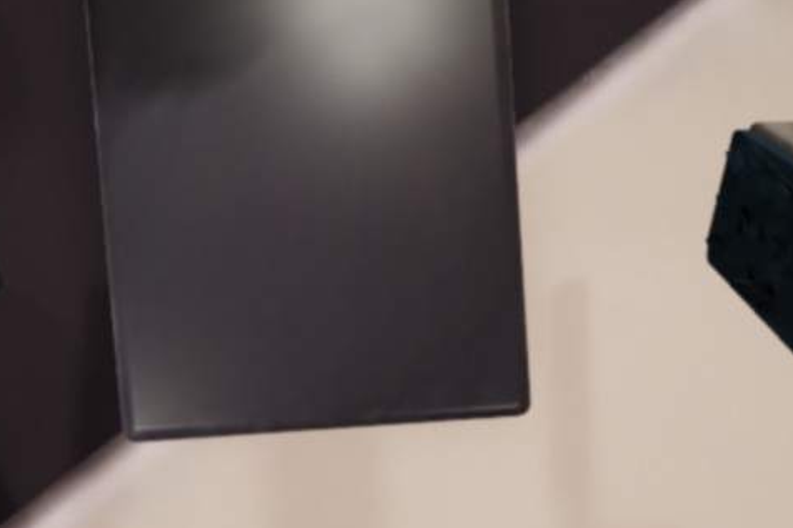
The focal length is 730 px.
Is moving up or moving down in the wrist cam view what aims the gripper at the surface at 10,438?
A: down
B: up
=> A: down
How far does the black square scale @ 240,119 sit from the gripper fingertips?
A: 38 millimeters
B: 63 millimeters
=> B: 63 millimeters
In gripper-forward terms, how far away is the surface at 10,438 from the tips?
A: 45 millimeters
B: 73 millimeters
=> A: 45 millimeters
Is the surface at 152,273 less than 50 millimeters away from the gripper tips or not?
A: Yes
B: No
=> B: No
How far are you from the surface at 618,12? Measure from the fingertips.
A: 27 millimeters
B: 106 millimeters
C: 53 millimeters
=> B: 106 millimeters
What's the horizontal offset of the surface at 10,438 from the tool tip in this view?
A: left by 79 millimeters
B: right by 79 millimeters
=> A: left by 79 millimeters
